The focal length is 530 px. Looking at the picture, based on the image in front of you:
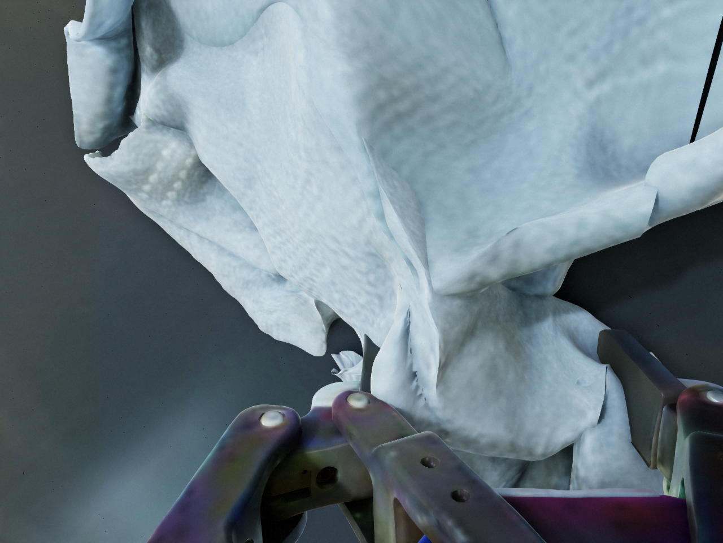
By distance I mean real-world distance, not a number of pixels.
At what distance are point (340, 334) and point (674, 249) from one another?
120 millimetres

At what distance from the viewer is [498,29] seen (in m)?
0.144

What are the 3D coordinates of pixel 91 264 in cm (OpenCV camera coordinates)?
(-12.8, -0.3, 25.3)

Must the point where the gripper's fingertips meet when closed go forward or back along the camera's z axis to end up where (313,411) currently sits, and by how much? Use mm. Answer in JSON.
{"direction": "back", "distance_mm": 43}

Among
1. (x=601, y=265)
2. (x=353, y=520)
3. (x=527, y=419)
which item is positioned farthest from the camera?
(x=601, y=265)

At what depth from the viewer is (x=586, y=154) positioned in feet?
0.481

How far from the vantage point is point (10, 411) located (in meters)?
0.310

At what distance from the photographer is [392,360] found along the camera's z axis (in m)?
0.119

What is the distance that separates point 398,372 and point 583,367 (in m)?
0.060

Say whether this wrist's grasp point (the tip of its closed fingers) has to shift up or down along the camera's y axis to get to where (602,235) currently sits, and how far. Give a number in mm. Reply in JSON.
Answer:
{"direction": "up", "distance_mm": 34}

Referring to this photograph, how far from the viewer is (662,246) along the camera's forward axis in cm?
16.3

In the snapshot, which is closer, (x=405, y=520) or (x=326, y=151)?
(x=405, y=520)

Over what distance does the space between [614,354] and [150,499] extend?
0.251 meters

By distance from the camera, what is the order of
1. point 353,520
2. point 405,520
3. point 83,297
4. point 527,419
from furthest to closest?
1. point 83,297
2. point 527,419
3. point 353,520
4. point 405,520

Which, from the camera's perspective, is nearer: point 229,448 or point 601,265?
point 229,448

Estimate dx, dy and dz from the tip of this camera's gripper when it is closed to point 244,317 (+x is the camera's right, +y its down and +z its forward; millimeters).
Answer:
(-89, -6, 61)

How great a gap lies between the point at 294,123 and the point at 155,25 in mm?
78

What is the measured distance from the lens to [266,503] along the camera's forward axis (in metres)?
0.113

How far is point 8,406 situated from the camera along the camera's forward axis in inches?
12.20

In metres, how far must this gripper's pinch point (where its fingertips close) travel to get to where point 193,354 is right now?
0.141

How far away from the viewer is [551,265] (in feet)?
0.437

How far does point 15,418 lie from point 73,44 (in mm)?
231

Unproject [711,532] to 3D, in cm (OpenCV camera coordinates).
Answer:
(4.9, 3.6, 7.4)

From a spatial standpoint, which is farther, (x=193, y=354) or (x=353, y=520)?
(x=193, y=354)

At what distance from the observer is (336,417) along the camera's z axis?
114mm

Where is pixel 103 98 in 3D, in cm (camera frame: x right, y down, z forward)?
(-9.4, -6.3, 19.4)

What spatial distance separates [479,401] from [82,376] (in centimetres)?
23.2
